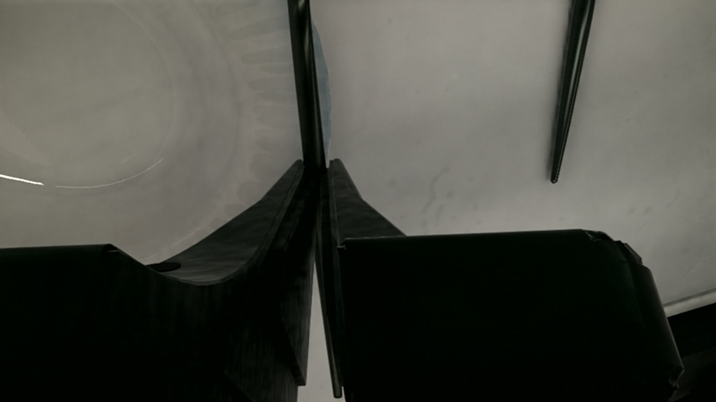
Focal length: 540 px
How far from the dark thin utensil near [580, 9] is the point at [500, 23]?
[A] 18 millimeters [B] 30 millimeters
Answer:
B
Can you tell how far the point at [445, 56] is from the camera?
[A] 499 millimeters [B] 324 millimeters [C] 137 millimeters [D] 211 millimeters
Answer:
D
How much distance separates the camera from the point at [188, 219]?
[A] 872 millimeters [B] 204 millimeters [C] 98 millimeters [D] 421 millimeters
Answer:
B
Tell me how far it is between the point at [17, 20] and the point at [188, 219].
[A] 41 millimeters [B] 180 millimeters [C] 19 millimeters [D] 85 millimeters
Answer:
D
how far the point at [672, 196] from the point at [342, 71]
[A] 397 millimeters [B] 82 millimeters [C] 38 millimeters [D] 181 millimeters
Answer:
D
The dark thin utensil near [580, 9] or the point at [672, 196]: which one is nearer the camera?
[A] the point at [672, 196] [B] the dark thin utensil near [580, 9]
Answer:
B
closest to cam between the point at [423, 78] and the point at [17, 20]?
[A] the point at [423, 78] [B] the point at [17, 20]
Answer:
B
